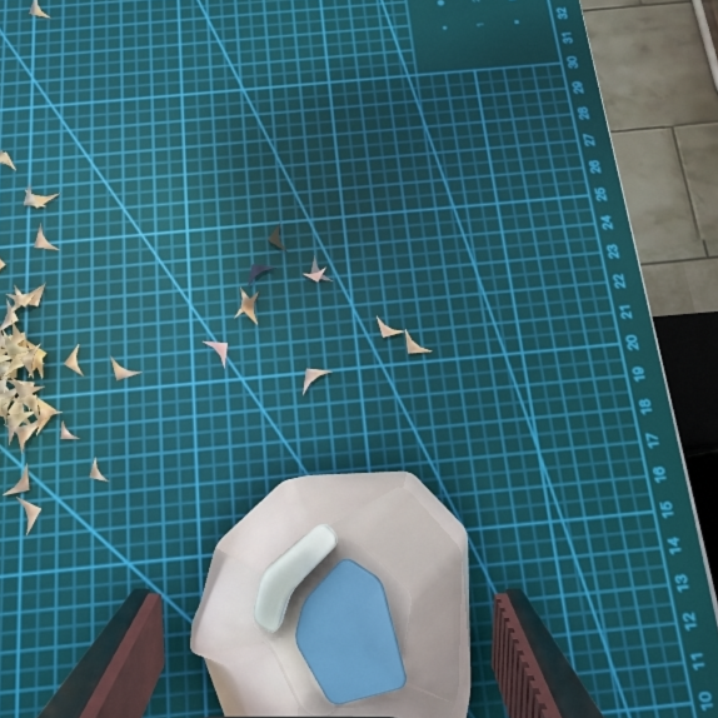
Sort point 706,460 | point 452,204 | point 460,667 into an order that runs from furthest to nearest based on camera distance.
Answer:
point 706,460, point 452,204, point 460,667

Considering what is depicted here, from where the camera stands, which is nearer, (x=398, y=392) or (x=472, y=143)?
(x=398, y=392)

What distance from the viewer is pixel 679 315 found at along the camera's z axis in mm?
1009

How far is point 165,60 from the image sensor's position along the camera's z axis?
232 millimetres

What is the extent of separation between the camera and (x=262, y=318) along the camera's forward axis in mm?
211

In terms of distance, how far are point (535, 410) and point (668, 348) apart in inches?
34.91

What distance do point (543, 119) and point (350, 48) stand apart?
0.233ft

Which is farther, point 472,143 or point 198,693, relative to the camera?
point 472,143

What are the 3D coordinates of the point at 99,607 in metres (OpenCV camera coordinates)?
(-0.073, 0.070, 0.190)

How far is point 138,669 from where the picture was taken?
0.147 m

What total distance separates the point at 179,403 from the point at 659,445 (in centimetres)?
14.4

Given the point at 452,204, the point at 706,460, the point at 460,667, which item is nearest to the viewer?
the point at 460,667

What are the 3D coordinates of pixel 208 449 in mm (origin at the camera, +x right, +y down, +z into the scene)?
(-45, 27, 201)

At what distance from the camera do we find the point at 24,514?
195 mm

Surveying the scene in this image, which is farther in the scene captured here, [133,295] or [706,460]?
[706,460]

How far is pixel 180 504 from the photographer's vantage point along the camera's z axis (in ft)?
0.646

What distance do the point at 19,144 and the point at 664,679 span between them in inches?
10.07

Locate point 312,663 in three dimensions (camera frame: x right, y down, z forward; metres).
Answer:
(-0.010, 0.066, 0.149)

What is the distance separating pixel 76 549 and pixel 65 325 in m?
0.067

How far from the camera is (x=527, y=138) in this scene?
0.745 ft

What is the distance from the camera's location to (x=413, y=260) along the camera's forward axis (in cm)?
21.6

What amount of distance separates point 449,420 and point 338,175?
0.289ft

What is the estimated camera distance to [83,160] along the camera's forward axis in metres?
0.222
